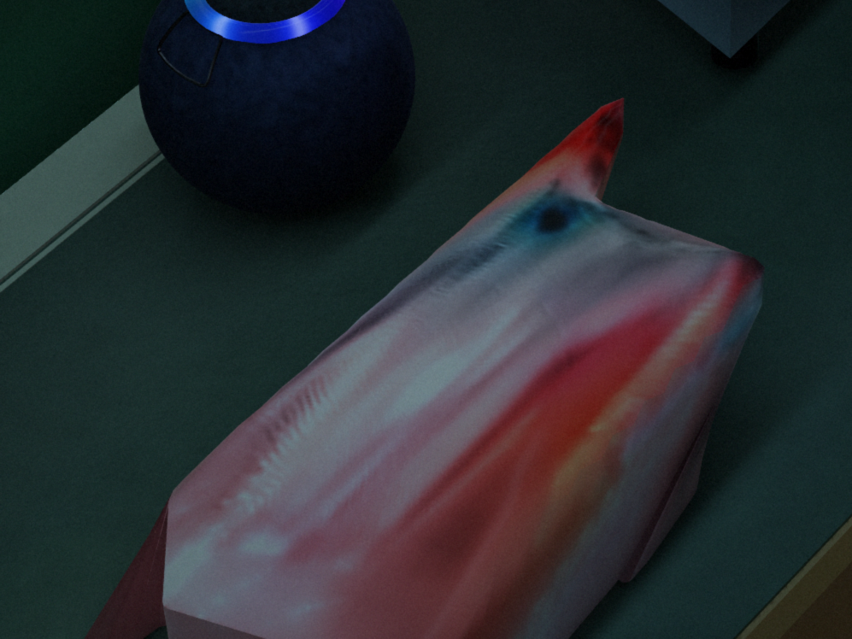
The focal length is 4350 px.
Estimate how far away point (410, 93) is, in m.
2.050
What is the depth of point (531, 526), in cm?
181.2
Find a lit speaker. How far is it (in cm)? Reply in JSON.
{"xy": [313, 117], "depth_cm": 200.3}
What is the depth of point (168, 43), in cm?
202.0
